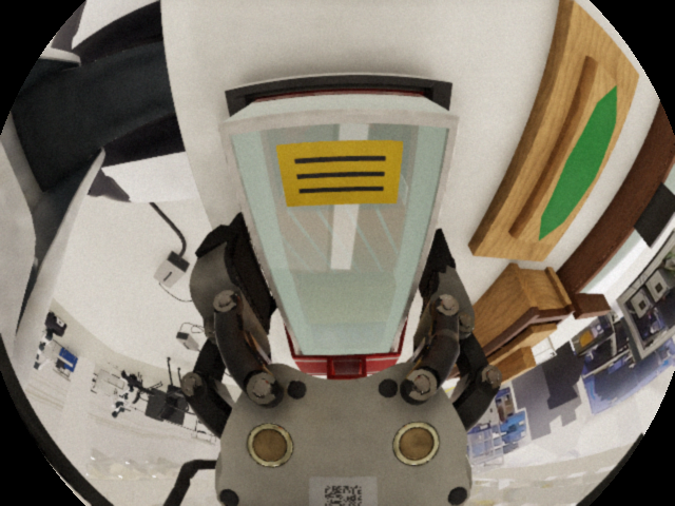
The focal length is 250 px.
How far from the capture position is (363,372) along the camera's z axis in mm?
126

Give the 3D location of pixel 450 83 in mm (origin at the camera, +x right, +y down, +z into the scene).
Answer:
(38, -57, 63)

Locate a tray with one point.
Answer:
(250,92)

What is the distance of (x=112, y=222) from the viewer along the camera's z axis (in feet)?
3.175

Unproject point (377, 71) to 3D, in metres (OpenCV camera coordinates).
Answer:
(0.015, -0.069, 0.075)

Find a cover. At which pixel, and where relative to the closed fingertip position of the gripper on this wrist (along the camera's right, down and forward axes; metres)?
[344, 228], offset (-0.001, 0.002, -0.060)

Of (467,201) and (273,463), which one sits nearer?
(273,463)

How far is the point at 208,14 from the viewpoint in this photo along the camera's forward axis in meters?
0.052

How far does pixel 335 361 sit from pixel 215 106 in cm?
14.6

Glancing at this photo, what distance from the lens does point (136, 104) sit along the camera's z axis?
305 mm

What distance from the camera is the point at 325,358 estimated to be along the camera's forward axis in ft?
0.440

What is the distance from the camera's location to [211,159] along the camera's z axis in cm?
10.0

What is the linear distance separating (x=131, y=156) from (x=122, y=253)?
1214 millimetres

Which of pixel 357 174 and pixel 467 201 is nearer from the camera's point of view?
pixel 357 174

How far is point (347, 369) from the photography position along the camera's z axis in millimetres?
150

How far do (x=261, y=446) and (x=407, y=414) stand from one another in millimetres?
41

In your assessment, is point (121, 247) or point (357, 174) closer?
point (357, 174)

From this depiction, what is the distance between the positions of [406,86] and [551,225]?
114 millimetres

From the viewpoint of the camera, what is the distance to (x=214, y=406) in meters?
0.061
